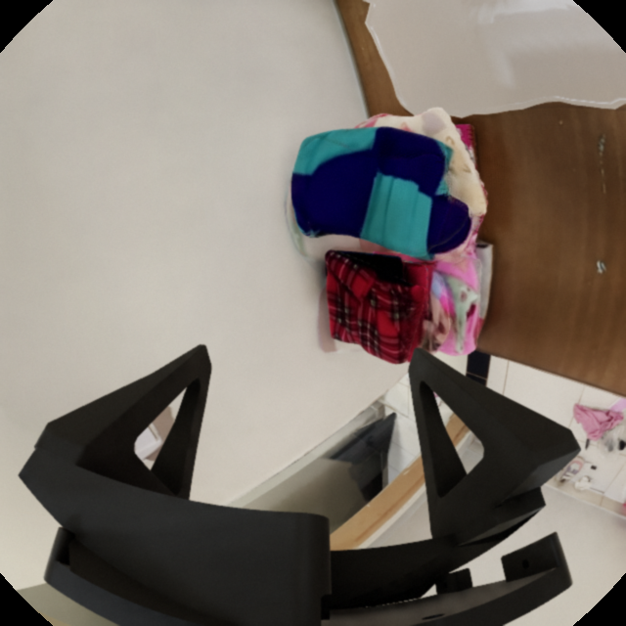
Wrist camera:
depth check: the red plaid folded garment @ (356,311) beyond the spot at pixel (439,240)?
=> yes
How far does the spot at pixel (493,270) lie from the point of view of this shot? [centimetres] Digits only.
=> 35.8
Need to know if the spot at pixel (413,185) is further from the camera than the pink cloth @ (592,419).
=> no
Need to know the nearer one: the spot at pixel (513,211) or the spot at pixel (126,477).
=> spot at pixel (126,477)
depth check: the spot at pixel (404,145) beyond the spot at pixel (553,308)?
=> no
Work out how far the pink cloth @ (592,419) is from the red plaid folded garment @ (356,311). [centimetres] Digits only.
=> 122.2
